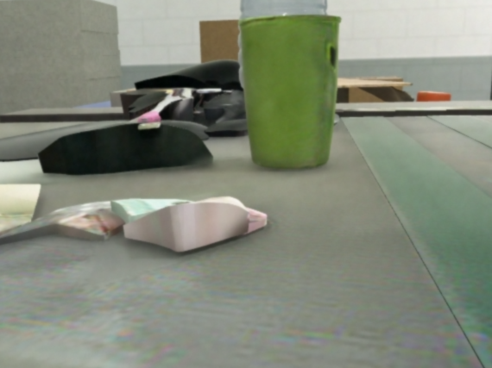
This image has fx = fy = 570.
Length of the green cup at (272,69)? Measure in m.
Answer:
Around 0.101 m long.
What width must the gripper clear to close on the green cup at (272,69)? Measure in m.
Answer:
I'd estimate 0.064 m.
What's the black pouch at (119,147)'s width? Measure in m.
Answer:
Roughly 0.035 m.
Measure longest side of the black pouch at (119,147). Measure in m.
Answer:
around 0.117 m
